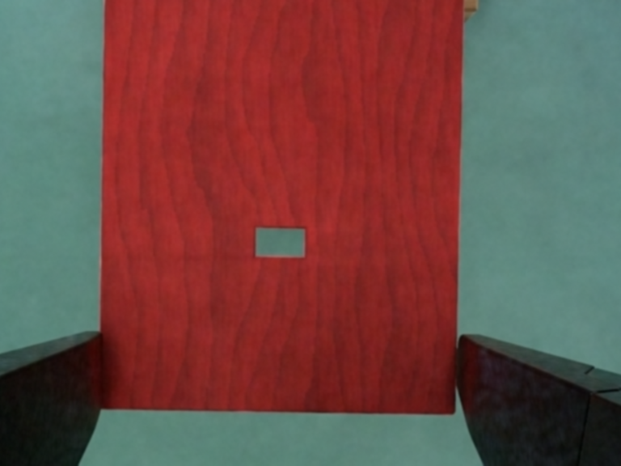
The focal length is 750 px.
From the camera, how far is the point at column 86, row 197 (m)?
0.259 meters
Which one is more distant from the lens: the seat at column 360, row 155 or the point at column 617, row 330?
The point at column 617, row 330
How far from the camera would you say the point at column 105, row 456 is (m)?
0.260 meters
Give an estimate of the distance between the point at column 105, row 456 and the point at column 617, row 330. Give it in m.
0.187 meters
